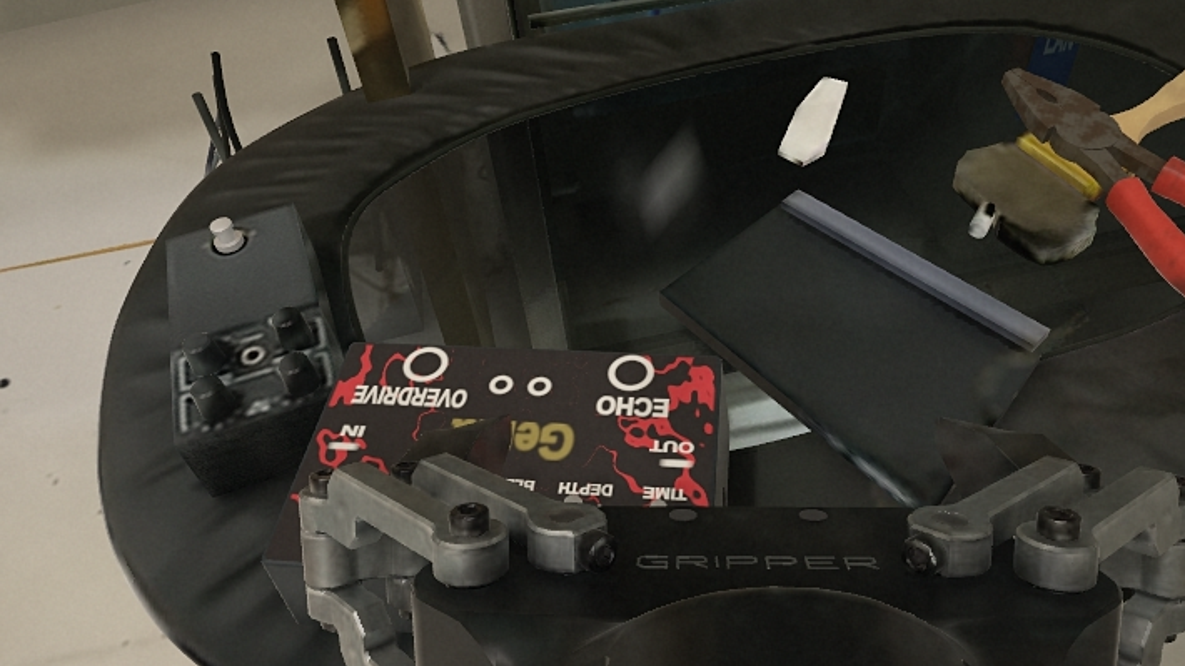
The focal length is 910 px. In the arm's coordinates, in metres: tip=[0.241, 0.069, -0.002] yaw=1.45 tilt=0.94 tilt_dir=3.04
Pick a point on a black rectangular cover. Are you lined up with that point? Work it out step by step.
Black rectangular cover: pixel (872, 399)
Going straight down, the gripper lands at: (716, 556)
Gap right in the picture ≈ 0.063 m
Gap up in the picture ≈ 0.078 m
Picture right, in the arm's axes = (cos(yaw), sin(yaw)) = (cos(1.45), sin(1.45)) = (0.121, 0.993)
Picture up, in the arm's axes = (-sin(yaw), cos(yaw)) = (-0.993, 0.121)
Move = gap right × picture right + gap up × picture up = 0.063 × (0.121, 0.993) + 0.078 × (-0.993, 0.121) = (-0.070, 0.072) m
Goal = tip + move = (0.241, 0.069) + (-0.070, 0.072) = (0.171, 0.141) m
Length of the move = √((-0.070)² + 0.072²) = 0.100 m
Lined up (within 0.02 m)? 0.100 ≥ 0.02, so no
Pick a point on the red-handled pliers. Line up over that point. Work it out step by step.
Red-handled pliers: pixel (1038, 95)
Going straight down, the gripper lands at: (716, 556)
Gap right in the picture ≈ 0.168 m
Gap up in the picture ≈ 0.252 m
Picture right, in the arm's axes = (cos(yaw), sin(yaw)) = (cos(1.45), sin(1.45)) = (0.121, 0.993)
Picture up, in the arm's axes = (-sin(yaw), cos(yaw)) = (-0.993, 0.121)
Move = gap right × picture right + gap up × picture up = 0.168 × (0.121, 0.993) + 0.252 × (-0.993, 0.121) = (-0.230, 0.197) m
Goal = tip + move = (0.241, 0.069) + (-0.230, 0.197) = (0.011, 0.266) m
Length of the move = √((-0.230)² + 0.197²) = 0.303 m
Lined up to begin with (within 0.02 m)? 0.303 ≥ 0.02, so no
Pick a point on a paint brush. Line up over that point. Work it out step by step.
Paint brush: pixel (1042, 222)
Going straight down, the gripper lands at: (716, 556)
Gap right in the picture ≈ 0.155 m
Gap up in the picture ≈ 0.180 m
Picture right, in the arm's axes = (cos(yaw), sin(yaw)) = (cos(1.45), sin(1.45)) = (0.121, 0.993)
Picture up, in the arm's axes = (-sin(yaw), cos(yaw)) = (-0.993, 0.121)
Move = gap right × picture right + gap up × picture up = 0.155 × (0.121, 0.993) + 0.180 × (-0.993, 0.121) = (-0.160, 0.176) m
Goal = tip + move = (0.241, 0.069) + (-0.160, 0.176) = (0.081, 0.245) m
Length of the move = √((-0.160)² + 0.176²) = 0.238 m
Lined up to begin with (within 0.02 m)? 0.238 ≥ 0.02, so no
